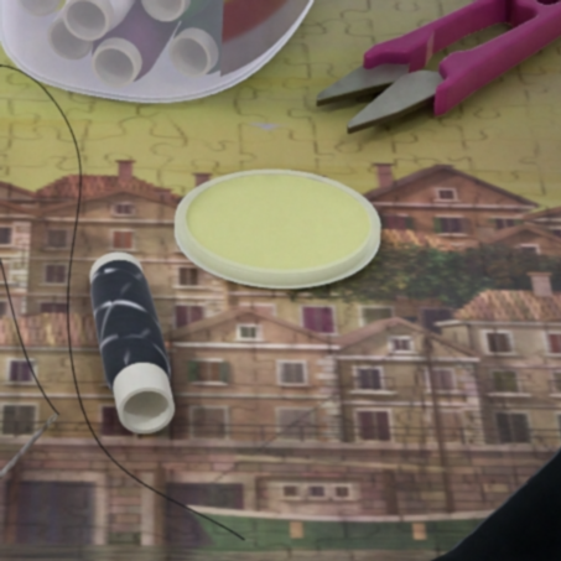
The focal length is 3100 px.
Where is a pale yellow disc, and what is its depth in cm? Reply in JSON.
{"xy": [315, 235], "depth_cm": 70.5}
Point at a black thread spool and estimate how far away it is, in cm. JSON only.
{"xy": [124, 320], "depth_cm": 65.3}
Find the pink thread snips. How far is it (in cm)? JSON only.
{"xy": [400, 88], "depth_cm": 76.0}
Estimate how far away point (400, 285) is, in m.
0.70
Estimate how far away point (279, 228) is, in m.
0.71
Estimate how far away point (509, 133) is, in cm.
75.9
